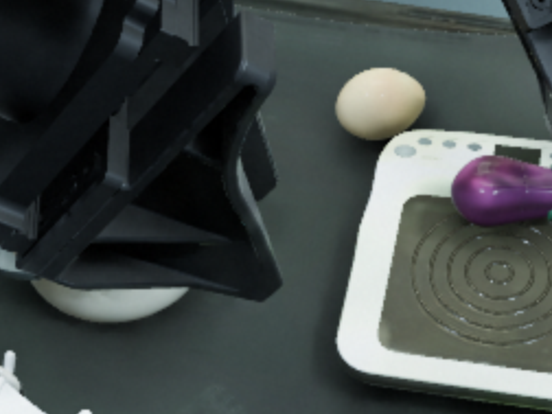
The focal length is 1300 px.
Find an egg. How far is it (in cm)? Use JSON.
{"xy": [382, 93], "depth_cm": 76.6}
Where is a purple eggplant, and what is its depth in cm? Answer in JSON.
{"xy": [493, 196], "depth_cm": 68.7}
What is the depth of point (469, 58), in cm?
84.2
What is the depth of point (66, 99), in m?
0.316
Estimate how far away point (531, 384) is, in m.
0.650
